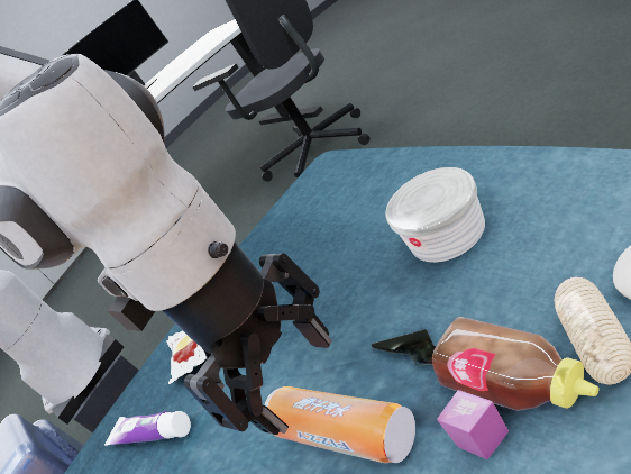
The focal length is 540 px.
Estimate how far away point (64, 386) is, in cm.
80.0
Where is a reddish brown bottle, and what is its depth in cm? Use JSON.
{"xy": [519, 365], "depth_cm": 42.3}
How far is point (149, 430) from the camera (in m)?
0.636
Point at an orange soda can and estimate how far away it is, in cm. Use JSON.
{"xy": [318, 411], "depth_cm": 48.8}
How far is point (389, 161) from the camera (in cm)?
83.4
